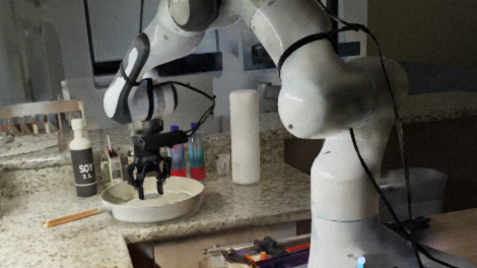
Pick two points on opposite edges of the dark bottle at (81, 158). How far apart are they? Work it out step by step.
True size ≈ 24.1 cm
Opposite edges: (76, 118), (87, 196)
Size in the image = √((87 − 76)² + (196 − 118)²) = 79 px
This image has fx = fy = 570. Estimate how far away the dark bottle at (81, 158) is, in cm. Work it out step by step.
Depth = focal length × true size ÷ size in the image = 570 × 24.1 ÷ 79 = 173.9 cm
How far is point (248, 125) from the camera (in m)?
1.703
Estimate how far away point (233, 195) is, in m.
1.669
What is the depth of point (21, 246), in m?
1.399
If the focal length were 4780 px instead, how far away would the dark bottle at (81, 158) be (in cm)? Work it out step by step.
Depth = focal length × true size ÷ size in the image = 4780 × 24.1 ÷ 79 = 1458.2 cm
